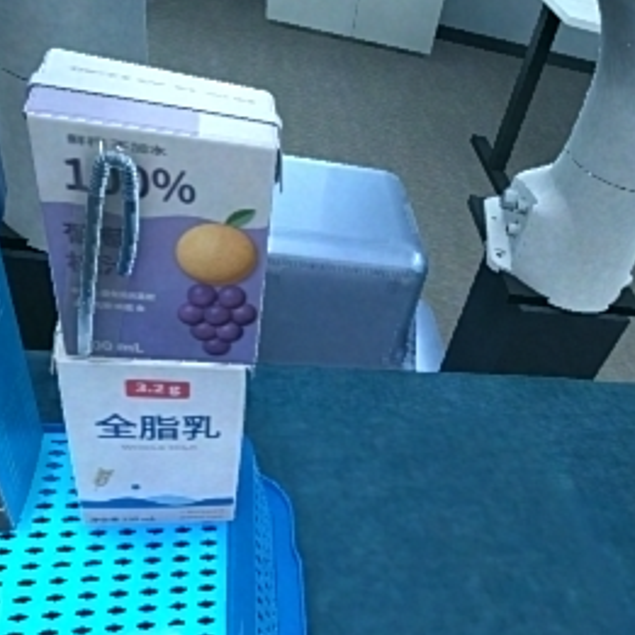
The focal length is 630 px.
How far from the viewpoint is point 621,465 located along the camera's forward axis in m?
0.505

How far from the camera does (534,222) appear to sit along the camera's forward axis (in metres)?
0.653

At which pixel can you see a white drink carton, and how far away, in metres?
(139, 461), 0.269 metres

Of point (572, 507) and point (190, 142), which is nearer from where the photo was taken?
point (190, 142)

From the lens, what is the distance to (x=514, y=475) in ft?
1.582

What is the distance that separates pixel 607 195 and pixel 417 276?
0.212 metres

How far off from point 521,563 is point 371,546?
11.1 centimetres

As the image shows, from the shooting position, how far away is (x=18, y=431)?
0.290 meters

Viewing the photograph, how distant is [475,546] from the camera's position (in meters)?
0.428

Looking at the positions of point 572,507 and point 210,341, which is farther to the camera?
point 572,507

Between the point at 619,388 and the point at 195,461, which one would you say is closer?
the point at 195,461

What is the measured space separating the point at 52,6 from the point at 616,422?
54.6cm

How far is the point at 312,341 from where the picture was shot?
0.740m

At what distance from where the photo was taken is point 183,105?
0.641 feet

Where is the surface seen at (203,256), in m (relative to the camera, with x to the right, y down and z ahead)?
(-0.034, -0.018, 0.210)

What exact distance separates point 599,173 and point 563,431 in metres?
0.255

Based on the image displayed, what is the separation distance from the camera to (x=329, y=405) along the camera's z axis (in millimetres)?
515

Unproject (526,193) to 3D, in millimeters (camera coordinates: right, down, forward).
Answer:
(237, -138, 697)
